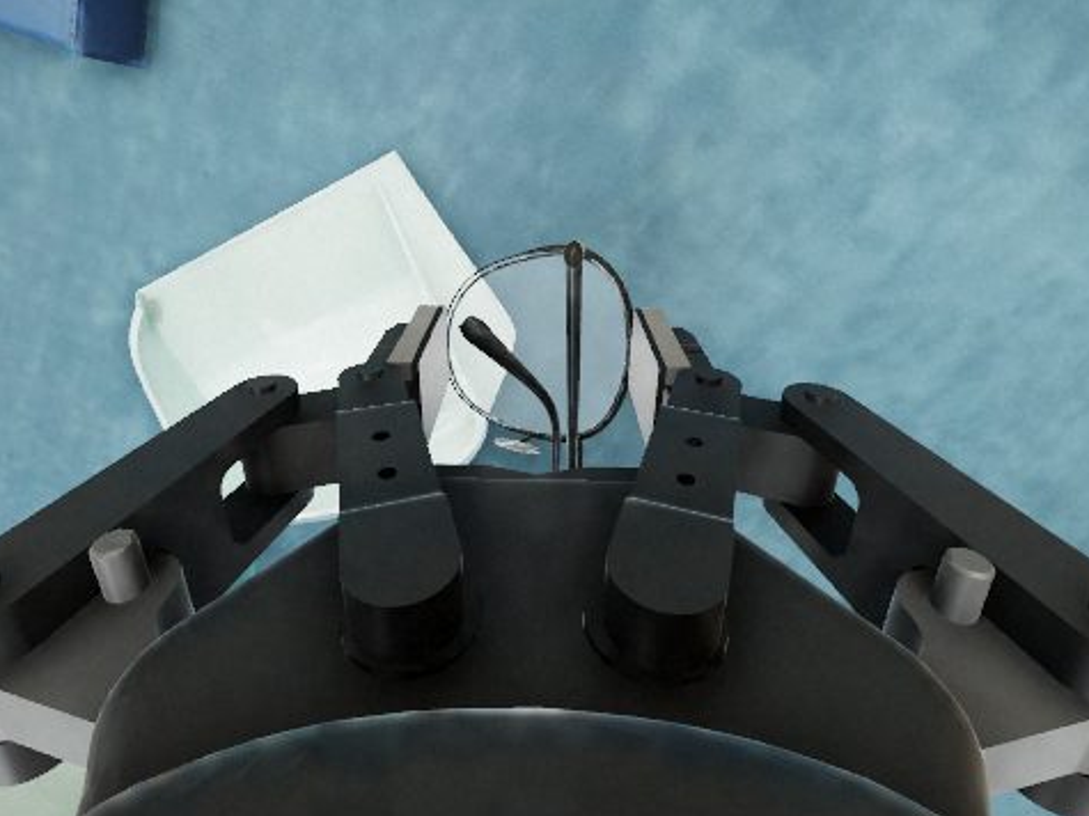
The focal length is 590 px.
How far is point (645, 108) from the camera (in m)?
0.227
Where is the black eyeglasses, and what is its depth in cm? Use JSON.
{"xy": [512, 319], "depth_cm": 15.6}
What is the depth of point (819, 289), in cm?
25.4
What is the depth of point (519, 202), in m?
0.240
